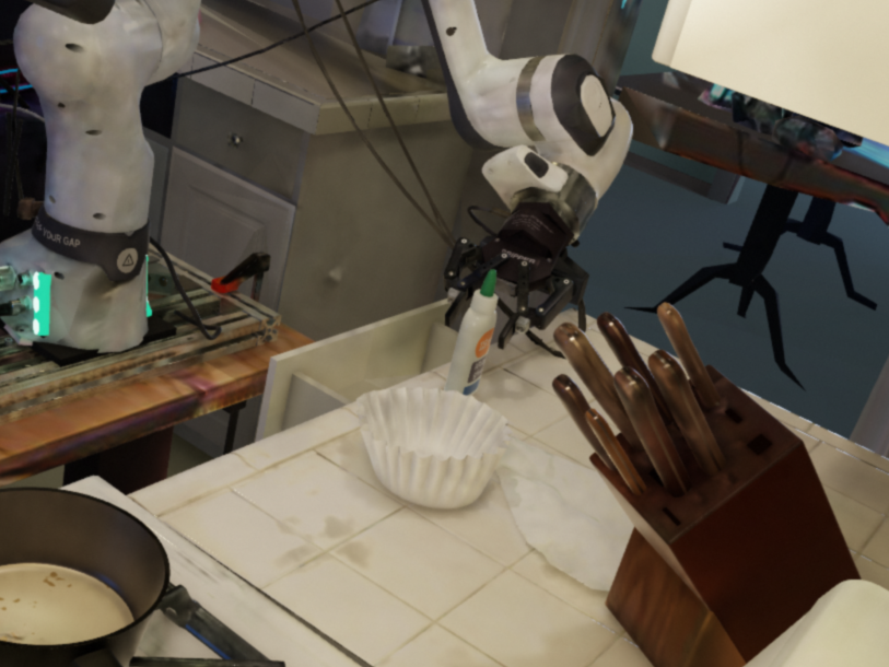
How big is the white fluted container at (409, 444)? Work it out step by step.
Real size ≈ 12.8 cm
Opposite edges: (366, 447), (507, 447)
Size in the image = 507 − 366 = 141 px
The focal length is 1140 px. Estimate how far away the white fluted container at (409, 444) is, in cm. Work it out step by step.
Distance = focal length × real size ÷ size in the image = 1140 × 12.8 ÷ 141 = 103.5 cm
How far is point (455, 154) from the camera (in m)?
2.614
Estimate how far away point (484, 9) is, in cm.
255.1
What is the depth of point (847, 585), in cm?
58.3
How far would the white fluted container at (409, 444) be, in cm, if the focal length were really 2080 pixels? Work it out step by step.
Distance = focal length × real size ÷ size in the image = 2080 × 12.8 ÷ 141 = 188.8 cm
